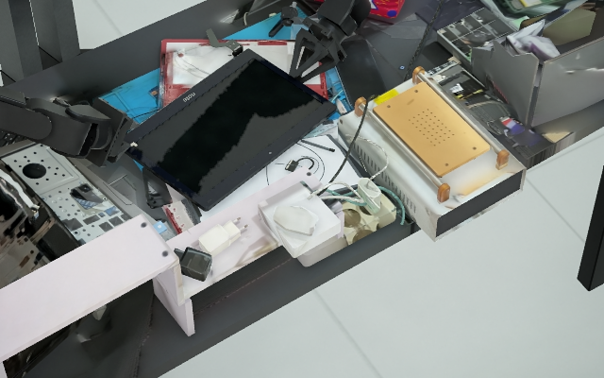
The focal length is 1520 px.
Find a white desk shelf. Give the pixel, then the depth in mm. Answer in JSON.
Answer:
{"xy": [125, 251], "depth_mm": 2293}

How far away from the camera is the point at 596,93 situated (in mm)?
2748

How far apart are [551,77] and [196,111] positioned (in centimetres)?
62.8

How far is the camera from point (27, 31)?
285.9 centimetres

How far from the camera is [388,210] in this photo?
2.569m

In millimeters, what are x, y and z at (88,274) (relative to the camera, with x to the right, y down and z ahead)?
(-319, 128, 2266)

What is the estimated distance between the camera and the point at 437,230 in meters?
2.546

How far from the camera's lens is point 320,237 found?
7.936 ft

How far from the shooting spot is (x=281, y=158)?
2.656 m

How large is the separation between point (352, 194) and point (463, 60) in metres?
0.386

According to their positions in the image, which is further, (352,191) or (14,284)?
(352,191)

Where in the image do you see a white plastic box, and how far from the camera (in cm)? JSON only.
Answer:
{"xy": [296, 243], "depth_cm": 239.9}

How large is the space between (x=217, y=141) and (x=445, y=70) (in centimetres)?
45.5

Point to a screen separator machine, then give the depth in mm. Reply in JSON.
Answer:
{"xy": [465, 182], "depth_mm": 2551}

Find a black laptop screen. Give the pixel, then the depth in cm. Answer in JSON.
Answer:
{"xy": [209, 130], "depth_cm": 267.9}

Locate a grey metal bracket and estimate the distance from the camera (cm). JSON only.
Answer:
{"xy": [584, 85], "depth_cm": 270.7}

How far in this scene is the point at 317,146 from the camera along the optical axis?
2675mm

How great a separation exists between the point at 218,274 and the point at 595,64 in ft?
2.609

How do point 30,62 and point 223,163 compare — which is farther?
point 30,62

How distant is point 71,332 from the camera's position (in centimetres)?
239.3

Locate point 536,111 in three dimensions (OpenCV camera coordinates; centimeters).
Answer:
(41.4, -13.6, 268.0)

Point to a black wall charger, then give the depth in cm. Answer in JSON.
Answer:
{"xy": [196, 267], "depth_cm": 237.1}
